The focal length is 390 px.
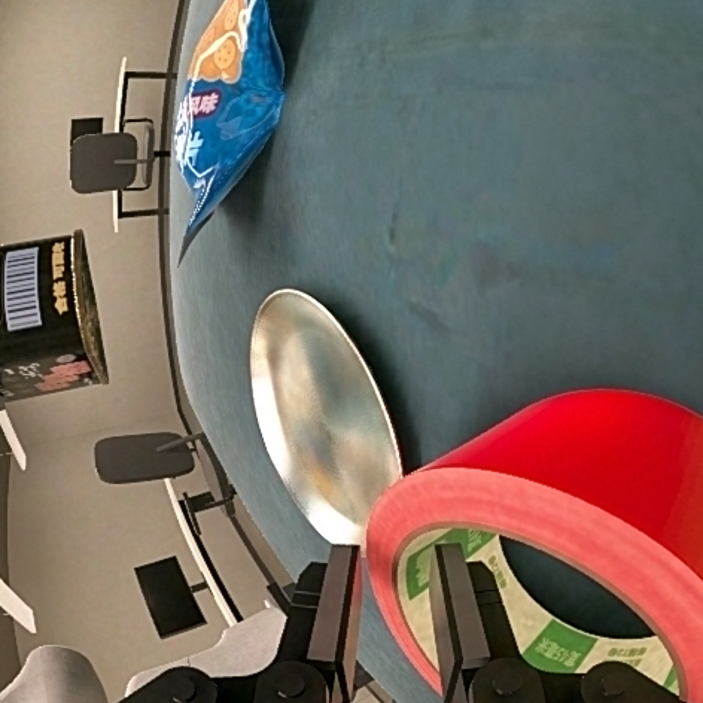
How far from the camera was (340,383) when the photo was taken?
0.18 m

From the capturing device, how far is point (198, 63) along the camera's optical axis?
169 mm

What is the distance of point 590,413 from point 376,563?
0.07 metres

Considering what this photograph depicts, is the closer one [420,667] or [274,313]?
[420,667]

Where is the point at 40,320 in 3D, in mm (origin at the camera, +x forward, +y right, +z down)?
(111, -113, -7)

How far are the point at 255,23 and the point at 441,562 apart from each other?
21.6 centimetres

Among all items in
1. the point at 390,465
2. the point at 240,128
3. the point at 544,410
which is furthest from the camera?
the point at 240,128

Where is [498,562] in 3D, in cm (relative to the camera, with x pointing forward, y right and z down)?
(11.4, 4.8, 7.3)

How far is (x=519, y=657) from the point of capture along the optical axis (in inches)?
2.17

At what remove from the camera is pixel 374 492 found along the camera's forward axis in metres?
0.17

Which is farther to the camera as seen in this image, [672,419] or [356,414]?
[356,414]

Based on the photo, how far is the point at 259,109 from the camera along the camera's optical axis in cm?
18.0

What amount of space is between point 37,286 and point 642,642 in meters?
0.23

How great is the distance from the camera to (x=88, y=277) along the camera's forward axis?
17.0cm

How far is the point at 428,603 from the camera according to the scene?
0.10 meters

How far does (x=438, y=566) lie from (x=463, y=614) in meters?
0.01

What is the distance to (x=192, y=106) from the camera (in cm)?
18.5
